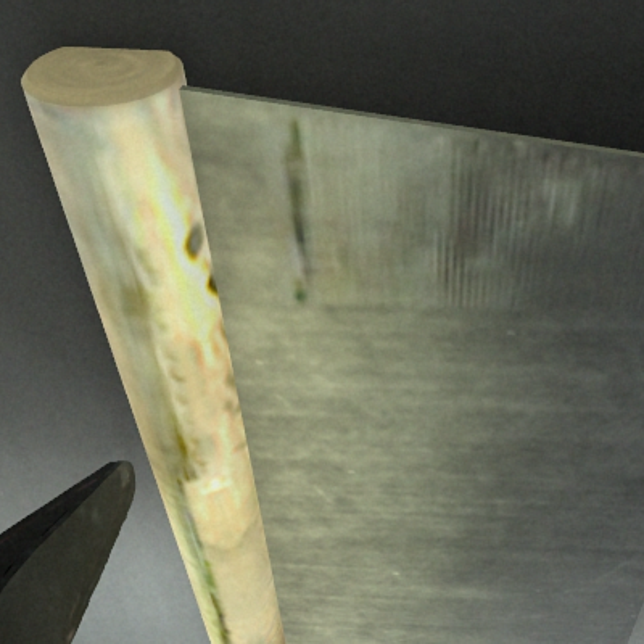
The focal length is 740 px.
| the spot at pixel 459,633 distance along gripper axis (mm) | 7 |
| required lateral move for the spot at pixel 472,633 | right |
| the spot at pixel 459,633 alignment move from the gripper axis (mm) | 8 right; 56 down |
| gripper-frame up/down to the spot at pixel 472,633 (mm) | 56 down |
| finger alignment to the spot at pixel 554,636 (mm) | 29 right; 56 down |
